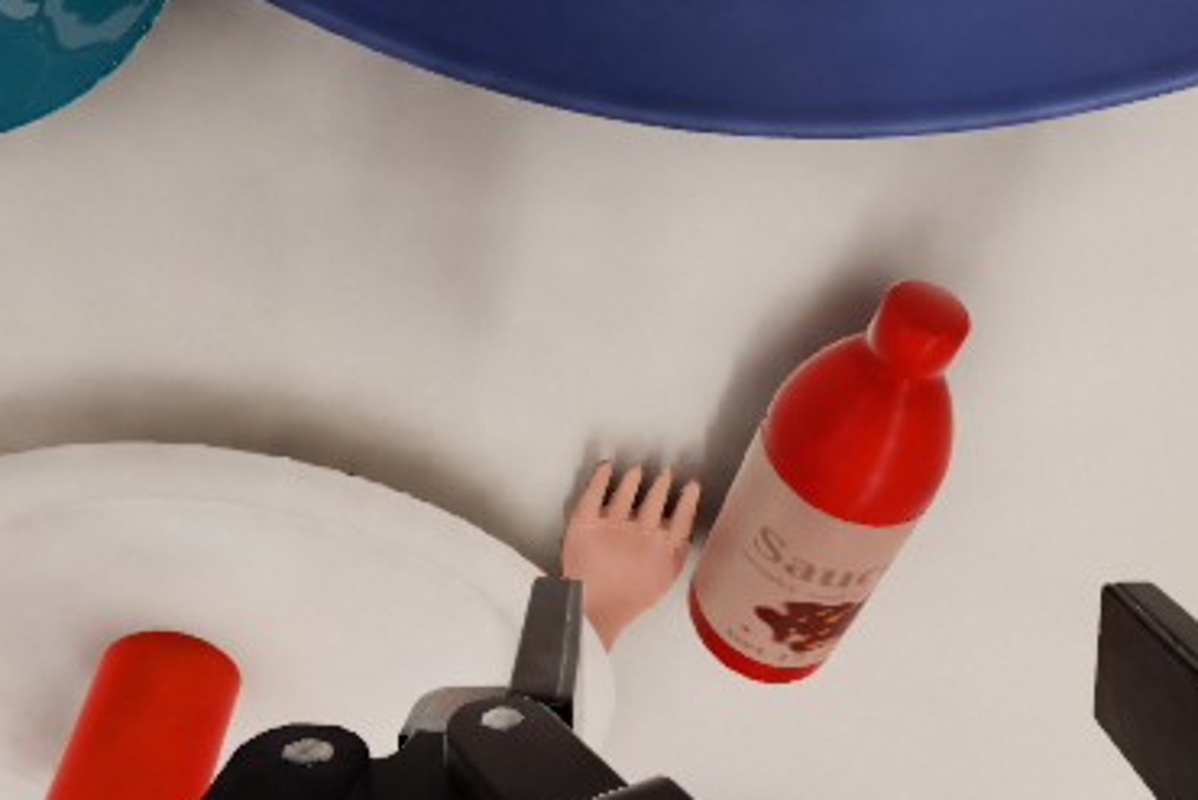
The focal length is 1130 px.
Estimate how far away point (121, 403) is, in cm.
22.9
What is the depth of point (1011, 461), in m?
0.23
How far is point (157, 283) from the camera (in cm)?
20.7
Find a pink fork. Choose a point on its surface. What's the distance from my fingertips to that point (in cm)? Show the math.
Where the fingertips would meet: at (833, 607), depth ≈ 16.7 cm
Pink fork: at (623, 539), depth ≈ 24.8 cm
Forward = object depth - fingertip depth = 24.8 - 16.7 = 8.1 cm
Right of the fingertips ≈ -2.9 cm
Down from the fingertips ≈ 0.5 cm
Straight-line distance = √(forward² + right² + down²) = √(8.1² + (-2.9)² + 0.5²) = 8.6 cm
